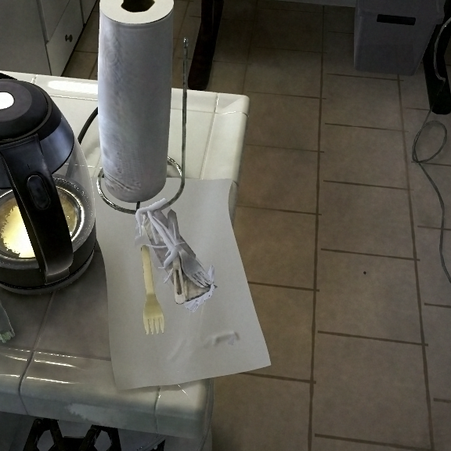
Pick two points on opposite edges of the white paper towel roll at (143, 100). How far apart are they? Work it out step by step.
Actual span ~ 9.1 cm
Edge pixels: (98, 100), (170, 101)
Apparent span = sqrt((170 - 98)**2 + (101 - 100)**2) = 72 px
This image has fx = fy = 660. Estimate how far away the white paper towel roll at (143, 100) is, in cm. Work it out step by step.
Depth = focal length * actual span / apparent span = 660 * 9.1 / 72 = 83.4 cm
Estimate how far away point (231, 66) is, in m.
2.704
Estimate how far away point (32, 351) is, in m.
0.778
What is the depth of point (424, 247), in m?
2.088
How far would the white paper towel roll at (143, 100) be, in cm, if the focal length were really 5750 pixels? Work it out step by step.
Depth = focal length * actual span / apparent span = 5750 * 9.1 / 72 = 726.7 cm
